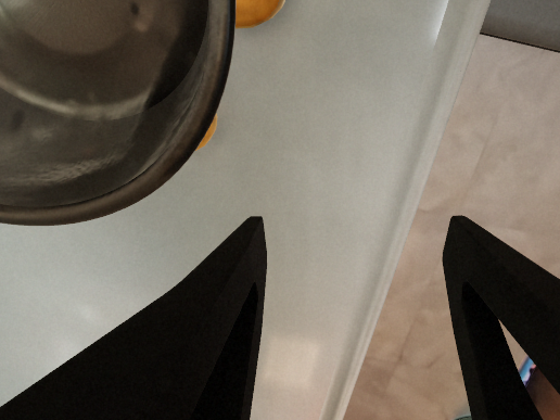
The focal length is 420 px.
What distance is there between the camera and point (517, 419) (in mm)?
73

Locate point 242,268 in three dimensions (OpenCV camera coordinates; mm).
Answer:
(-6, 10, 75)

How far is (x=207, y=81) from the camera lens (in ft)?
0.446

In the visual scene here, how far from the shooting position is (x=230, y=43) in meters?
0.129

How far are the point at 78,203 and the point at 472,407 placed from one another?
0.492 feet

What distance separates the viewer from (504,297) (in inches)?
2.55

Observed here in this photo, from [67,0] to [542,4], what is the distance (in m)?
0.772

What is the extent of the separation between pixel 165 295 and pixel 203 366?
0.012 m

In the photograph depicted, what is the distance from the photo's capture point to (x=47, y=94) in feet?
0.708

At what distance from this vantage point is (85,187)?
0.179 meters

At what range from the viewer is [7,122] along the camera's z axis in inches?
8.11

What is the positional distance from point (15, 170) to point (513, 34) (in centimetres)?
80.8

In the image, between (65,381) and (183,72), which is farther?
(183,72)

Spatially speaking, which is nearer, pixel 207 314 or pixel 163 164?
pixel 207 314

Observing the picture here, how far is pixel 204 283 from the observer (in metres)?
0.065

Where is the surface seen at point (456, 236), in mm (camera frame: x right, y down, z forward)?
(38, 6, 87)

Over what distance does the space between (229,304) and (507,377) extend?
54 mm

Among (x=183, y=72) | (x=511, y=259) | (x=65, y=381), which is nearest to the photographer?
(x=65, y=381)

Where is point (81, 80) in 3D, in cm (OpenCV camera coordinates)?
(-9.6, -6.4, 21.4)

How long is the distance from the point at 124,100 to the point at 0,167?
59 millimetres

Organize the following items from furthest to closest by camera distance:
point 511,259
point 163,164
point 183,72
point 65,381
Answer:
point 183,72, point 163,164, point 511,259, point 65,381

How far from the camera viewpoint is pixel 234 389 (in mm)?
81

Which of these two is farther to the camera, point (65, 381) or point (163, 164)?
point (163, 164)
